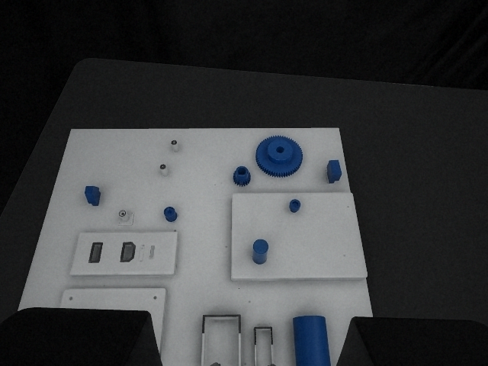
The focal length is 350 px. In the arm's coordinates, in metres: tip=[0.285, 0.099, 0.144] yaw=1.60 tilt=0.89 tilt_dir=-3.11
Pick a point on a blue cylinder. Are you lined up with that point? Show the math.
Blue cylinder: pixel (261, 246)
Going straight down, the gripper lands: below the image
Offset right in the image ≈ 0.017 m
Offset up in the image ≈ 0.118 m
Image right, in the arm's axes = (cos(yaw), sin(yaw)) = (cos(1.60), sin(1.60)) = (-0.029, 1.000)
Image up, in the arm's axes = (-sin(yaw), cos(yaw)) = (-1.000, -0.029)
Move = offset right × image right + offset up × image up = 0.017 × (-0.029, 1.000) + 0.118 × (-1.000, -0.029) = (-0.118, 0.014) m
Goal = tip + move = (0.285, 0.099) + (-0.118, 0.014) = (0.167, 0.113) m
Length of the move = √((-0.118)² + 0.014²) = 0.119 m
Lined up (within 0.02 m)? 0.119 ≥ 0.02, so no
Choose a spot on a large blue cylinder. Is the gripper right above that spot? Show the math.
Large blue cylinder: pixel (306, 332)
Going straight down, the gripper lands: below the image
Offset right in the image ≈ 0.061 m
Offset up in the image ≈ 0.039 m
Image right, in the arm's axes = (cos(yaw), sin(yaw)) = (cos(1.60), sin(1.60)) = (-0.029, 1.000)
Image up, in the arm's axes = (-sin(yaw), cos(yaw)) = (-1.000, -0.029)
Move = offset right × image right + offset up × image up = 0.061 × (-0.029, 1.000) + 0.039 × (-1.000, -0.029) = (-0.041, 0.060) m
Goal = tip + move = (0.285, 0.099) + (-0.041, 0.060) = (0.244, 0.159) m
Length of the move = √((-0.041)² + 0.060²) = 0.073 m
Lined up (within 0.02 m)? 0.073 ≥ 0.02, so no
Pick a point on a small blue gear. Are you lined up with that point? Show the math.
Small blue gear: pixel (244, 174)
Going straight down, the gripper lands: below the image
Offset right in the image ≈ -0.004 m
Offset up in the image ≈ 0.221 m
Image right, in the arm's axes = (cos(yaw), sin(yaw)) = (cos(1.60), sin(1.60)) = (-0.029, 1.000)
Image up, in the arm's axes = (-sin(yaw), cos(yaw)) = (-1.000, -0.029)
Move = offset right × image right + offset up × image up = -0.004 × (-0.029, 1.000) + 0.221 × (-1.000, -0.029) = (-0.221, -0.010) m
Goal = tip + move = (0.285, 0.099) + (-0.221, -0.010) = (0.064, 0.089) m
Length of the move = √((-0.221)² + (-0.010)²) = 0.221 m
Lined up (within 0.02 m)? 0.221 ≥ 0.02, so no
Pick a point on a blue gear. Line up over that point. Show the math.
Blue gear: pixel (275, 150)
Going straight down, the gripper lands: below the image
Offset right in the image ≈ 0.037 m
Offset up in the image ≈ 0.259 m
Image right, in the arm's axes = (cos(yaw), sin(yaw)) = (cos(1.60), sin(1.60)) = (-0.029, 1.000)
Image up, in the arm's axes = (-sin(yaw), cos(yaw)) = (-1.000, -0.029)
Move = offset right × image right + offset up × image up = 0.037 × (-0.029, 1.000) + 0.259 × (-1.000, -0.029) = (-0.260, 0.029) m
Goal = tip + move = (0.285, 0.099) + (-0.260, 0.029) = (0.025, 0.128) m
Length of the move = √((-0.260)² + 0.029²) = 0.262 m
Already lined up (within 0.02 m)? 0.262 ≥ 0.02, so no
